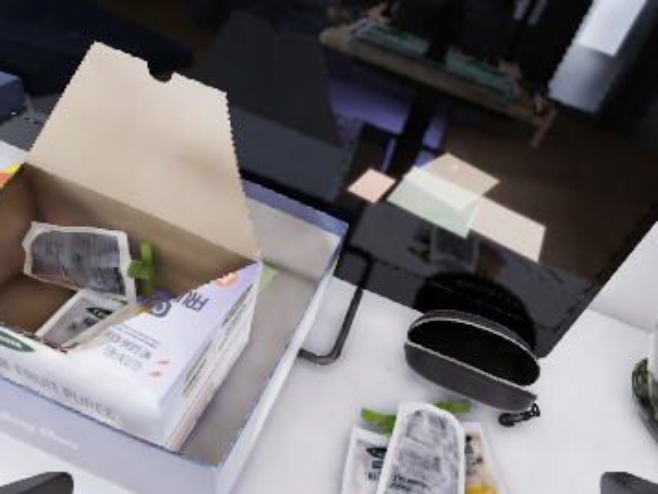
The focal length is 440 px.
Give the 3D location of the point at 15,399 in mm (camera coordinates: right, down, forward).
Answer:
(-211, 99, 345)

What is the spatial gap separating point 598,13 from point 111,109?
16.21 inches

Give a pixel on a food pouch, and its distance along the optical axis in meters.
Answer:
(432, 437), 0.439 meters

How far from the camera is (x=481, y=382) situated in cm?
47.4

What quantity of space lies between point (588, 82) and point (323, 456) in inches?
16.62

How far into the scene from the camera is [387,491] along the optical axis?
40.6cm

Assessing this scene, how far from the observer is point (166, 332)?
34.4 cm

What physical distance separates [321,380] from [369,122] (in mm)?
284

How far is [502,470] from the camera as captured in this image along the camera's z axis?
1.543ft

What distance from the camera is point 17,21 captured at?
0.50 m

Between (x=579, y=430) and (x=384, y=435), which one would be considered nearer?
(x=384, y=435)

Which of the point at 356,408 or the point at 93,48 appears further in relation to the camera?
the point at 356,408

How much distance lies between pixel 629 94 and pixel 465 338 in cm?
33.5

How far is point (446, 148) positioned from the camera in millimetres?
420

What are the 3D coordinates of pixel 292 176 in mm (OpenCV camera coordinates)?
(-38, -86, 500)

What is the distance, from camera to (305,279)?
0.58 metres

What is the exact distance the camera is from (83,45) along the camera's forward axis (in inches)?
19.23

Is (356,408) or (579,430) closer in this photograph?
(356,408)
